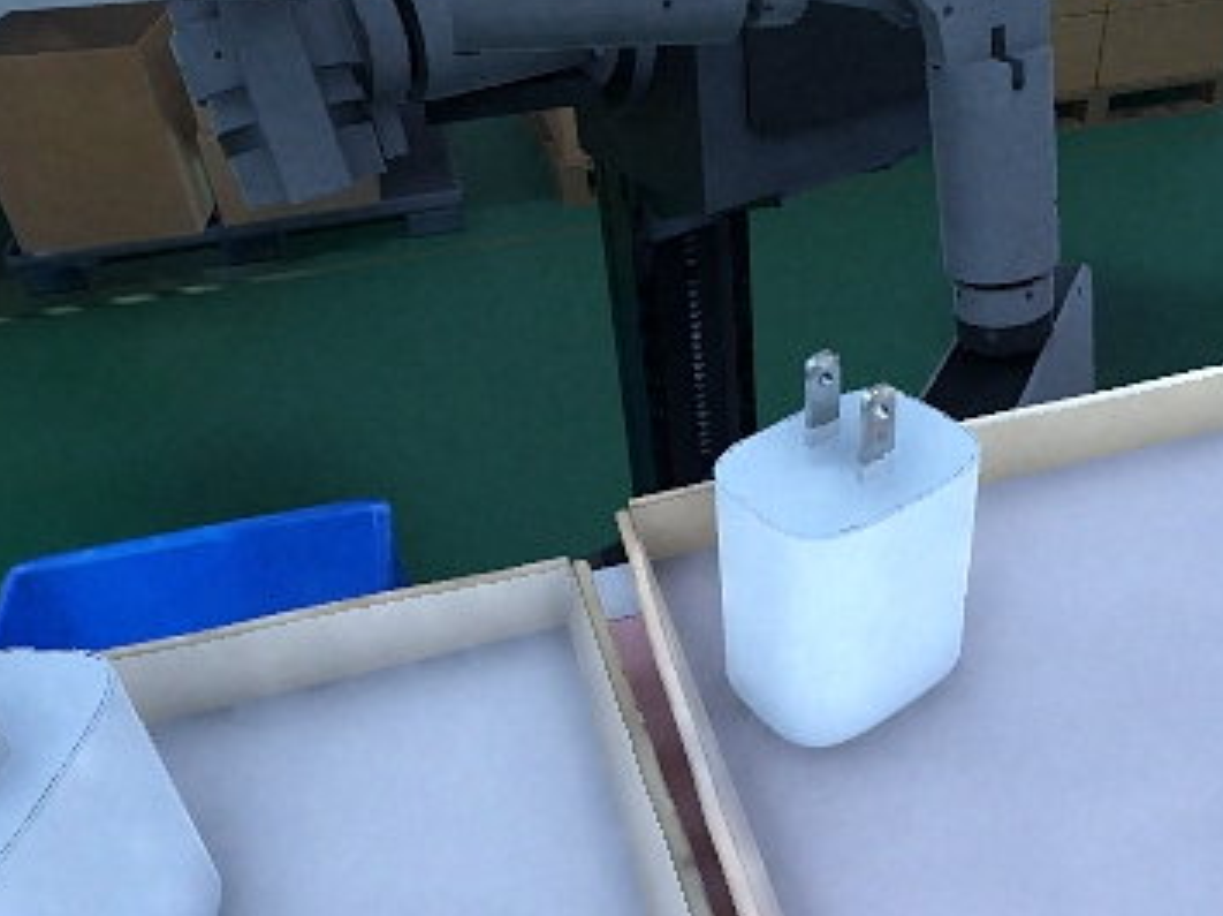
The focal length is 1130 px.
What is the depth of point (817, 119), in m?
0.834
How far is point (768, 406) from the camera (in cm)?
251.9
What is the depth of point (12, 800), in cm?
12.8
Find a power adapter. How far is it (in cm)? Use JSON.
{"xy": [844, 551], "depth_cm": 16.5}
